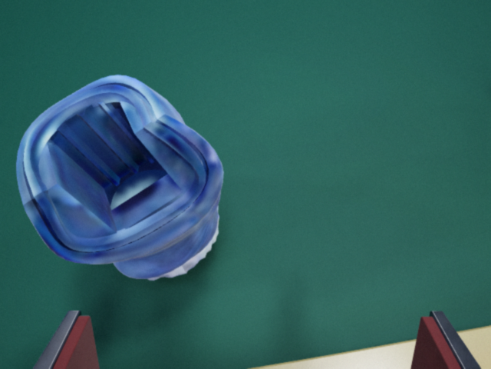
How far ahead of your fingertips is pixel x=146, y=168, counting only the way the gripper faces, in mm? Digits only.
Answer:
157
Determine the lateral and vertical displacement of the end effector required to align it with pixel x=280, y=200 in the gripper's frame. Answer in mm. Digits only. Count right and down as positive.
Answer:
[20, 34]
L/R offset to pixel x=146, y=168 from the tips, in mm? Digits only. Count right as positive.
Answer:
-63
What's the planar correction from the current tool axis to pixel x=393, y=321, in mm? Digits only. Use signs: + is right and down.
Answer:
[85, 88]
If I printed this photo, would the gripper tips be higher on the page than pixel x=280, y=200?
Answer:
no
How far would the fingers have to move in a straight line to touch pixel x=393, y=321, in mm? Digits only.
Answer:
167
